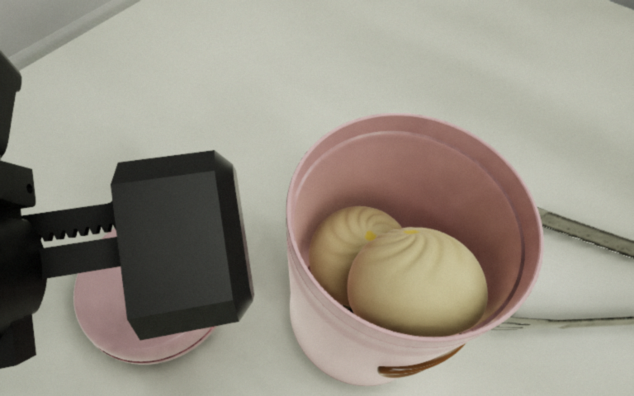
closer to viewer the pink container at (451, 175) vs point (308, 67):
pink container at (451, 175)
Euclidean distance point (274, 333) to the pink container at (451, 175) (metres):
0.168
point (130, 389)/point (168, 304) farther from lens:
point (130, 389)
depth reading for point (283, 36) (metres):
0.443
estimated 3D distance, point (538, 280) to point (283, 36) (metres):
0.357
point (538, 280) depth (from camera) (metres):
0.306
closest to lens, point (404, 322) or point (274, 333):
point (404, 322)
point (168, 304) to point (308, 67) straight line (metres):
0.346
